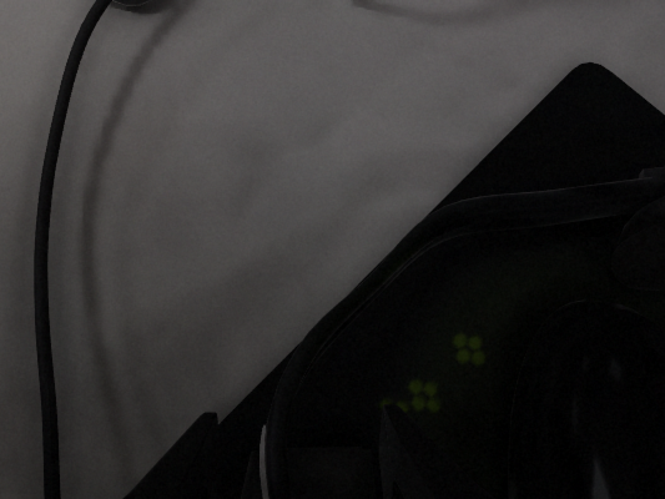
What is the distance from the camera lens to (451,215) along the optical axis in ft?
0.457

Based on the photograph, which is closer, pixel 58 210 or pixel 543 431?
pixel 543 431

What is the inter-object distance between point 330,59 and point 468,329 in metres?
0.115

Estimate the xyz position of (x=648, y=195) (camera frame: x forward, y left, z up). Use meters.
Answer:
(0.155, -0.095, 0.016)

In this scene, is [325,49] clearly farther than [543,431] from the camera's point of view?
Yes

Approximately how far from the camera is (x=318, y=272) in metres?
0.173

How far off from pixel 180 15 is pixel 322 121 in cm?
7.2

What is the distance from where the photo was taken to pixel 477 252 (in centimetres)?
17.8

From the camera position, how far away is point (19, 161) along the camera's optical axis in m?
0.173

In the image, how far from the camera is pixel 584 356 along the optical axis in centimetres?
14.9

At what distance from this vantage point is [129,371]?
0.521 ft

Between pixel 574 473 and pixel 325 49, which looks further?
pixel 325 49

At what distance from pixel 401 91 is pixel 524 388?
11.6 centimetres

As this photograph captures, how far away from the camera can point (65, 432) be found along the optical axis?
0.152 metres

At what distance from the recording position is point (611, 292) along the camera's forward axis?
179 mm

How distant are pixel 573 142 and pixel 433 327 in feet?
0.297

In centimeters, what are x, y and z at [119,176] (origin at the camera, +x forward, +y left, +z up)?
(17.5, 7.7, 2.6)
